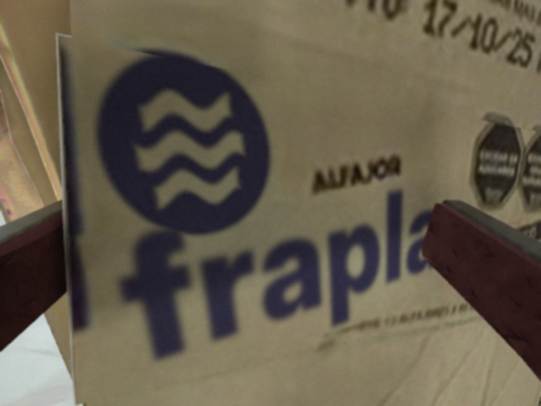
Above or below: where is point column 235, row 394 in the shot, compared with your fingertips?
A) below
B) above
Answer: A
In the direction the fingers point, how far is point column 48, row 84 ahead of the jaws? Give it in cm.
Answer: 2.0 centimeters
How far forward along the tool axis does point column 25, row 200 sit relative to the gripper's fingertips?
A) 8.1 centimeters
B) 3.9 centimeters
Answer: A
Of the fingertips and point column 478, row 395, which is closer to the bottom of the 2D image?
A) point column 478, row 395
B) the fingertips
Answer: A
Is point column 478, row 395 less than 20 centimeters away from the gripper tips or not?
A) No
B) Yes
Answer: B
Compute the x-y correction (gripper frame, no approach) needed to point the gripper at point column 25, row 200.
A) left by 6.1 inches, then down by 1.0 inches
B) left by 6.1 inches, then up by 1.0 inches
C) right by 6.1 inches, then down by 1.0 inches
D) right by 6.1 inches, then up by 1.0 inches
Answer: A
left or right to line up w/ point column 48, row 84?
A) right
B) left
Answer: B
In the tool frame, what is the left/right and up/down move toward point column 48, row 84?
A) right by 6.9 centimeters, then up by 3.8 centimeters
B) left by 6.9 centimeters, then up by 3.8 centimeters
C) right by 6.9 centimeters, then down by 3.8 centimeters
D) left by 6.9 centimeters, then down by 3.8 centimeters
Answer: B
